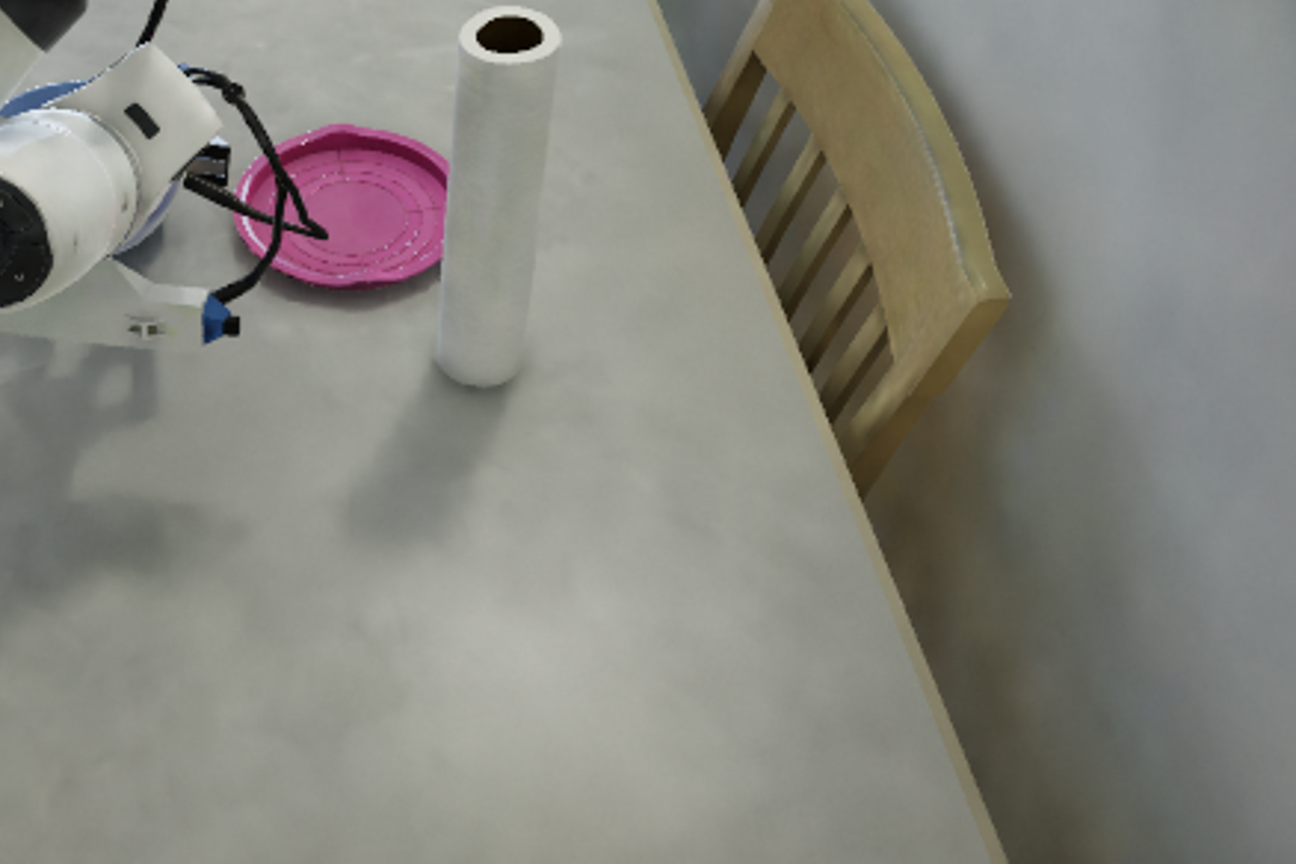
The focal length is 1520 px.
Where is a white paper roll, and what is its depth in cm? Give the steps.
Pixel: (474, 241)
Edge pixels: (447, 190), (541, 201)
Size in pixels = √((541 - 447)² + (201 - 190)²) = 95 px
Real size ≈ 5.9 cm
Distance = focal length × real size / size in pixels = 1520 × 5.9 / 95 = 94.4 cm
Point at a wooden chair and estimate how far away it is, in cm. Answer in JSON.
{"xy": [945, 315], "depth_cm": 99.2}
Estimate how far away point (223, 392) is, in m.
1.035
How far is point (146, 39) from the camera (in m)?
0.853
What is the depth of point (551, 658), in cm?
91.1
